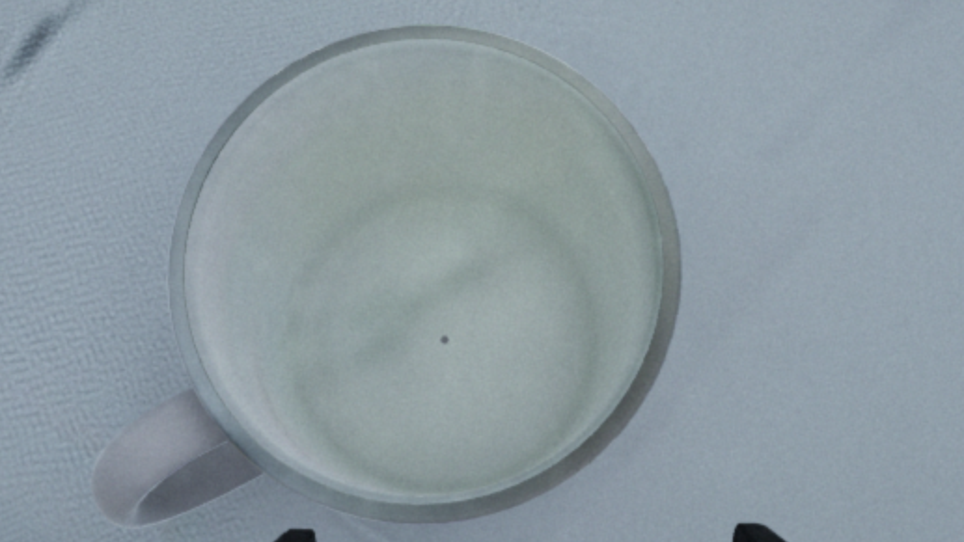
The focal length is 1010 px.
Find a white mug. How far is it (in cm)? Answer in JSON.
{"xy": [491, 250], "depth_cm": 25.2}
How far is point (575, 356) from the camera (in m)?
0.24
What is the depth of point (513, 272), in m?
0.25
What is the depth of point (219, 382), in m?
0.17
